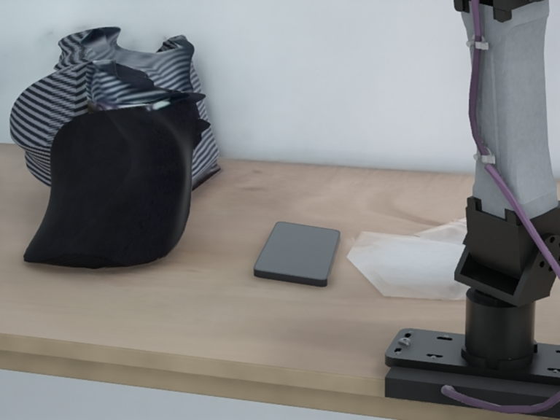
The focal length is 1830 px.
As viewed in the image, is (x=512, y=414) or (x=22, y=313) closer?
(x=512, y=414)

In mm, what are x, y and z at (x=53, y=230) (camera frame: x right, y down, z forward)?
(-238, 21, 1931)

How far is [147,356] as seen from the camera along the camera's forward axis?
1.731m

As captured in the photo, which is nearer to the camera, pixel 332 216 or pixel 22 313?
pixel 22 313

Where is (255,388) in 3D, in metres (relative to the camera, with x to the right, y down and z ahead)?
(-0.023, 0.170, 1.753)

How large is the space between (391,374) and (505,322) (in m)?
0.113

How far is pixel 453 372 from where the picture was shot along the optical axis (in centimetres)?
164.0

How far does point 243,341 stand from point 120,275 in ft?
0.725

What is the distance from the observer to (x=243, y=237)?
2.017 m

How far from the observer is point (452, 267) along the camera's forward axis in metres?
1.906

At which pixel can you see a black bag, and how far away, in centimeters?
(125, 185), 188.7 centimeters

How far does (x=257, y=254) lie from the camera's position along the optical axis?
1.965m

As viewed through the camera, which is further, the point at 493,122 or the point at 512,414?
the point at 512,414

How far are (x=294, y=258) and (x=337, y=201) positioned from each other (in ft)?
0.699

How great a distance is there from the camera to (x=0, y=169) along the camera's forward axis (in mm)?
2256

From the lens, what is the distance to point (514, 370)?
5.333 ft

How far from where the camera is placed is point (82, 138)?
1957mm

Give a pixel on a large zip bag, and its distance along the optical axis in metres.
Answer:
(408, 273), 1.894 metres

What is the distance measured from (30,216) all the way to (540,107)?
731 millimetres
